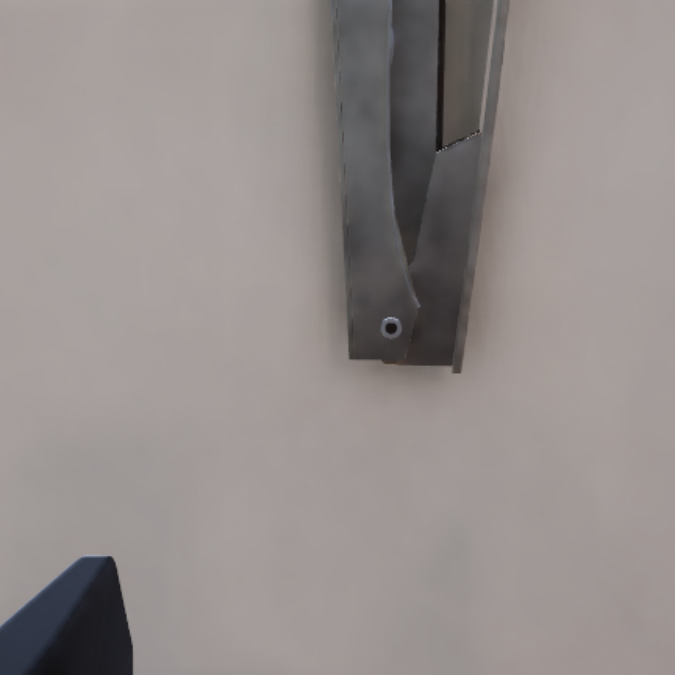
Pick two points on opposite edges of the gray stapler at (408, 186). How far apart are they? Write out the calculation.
True size ≈ 2.2 cm
Opposite edges: (341, 186), (487, 186)
Size in pixels = 487 - 341 = 146 px
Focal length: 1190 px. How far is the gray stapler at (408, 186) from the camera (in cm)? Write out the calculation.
Distance = focal length × true size / size in pixels = 1190 × 2.2 / 146 = 17.9 cm
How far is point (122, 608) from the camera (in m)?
0.11
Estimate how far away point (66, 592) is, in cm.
9.7
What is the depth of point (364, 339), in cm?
18.4
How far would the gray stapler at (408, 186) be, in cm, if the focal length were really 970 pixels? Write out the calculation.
Distance = focal length × true size / size in pixels = 970 × 2.2 / 146 = 14.6 cm
